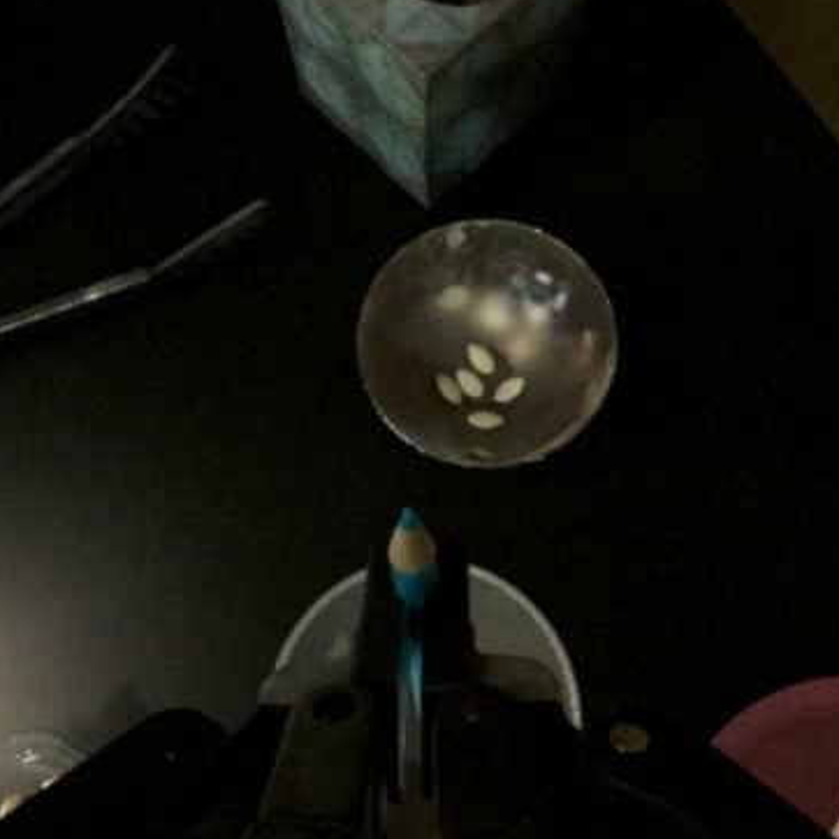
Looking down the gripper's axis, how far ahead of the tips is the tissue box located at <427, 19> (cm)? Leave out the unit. 31.3
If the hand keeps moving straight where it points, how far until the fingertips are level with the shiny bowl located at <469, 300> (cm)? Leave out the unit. 34.7
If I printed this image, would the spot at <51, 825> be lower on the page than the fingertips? Yes
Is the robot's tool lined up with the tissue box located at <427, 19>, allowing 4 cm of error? No
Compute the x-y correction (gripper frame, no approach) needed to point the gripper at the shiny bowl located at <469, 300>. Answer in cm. 1.1 right, then 6.6 down
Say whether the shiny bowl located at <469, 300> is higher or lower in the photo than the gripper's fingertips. Higher
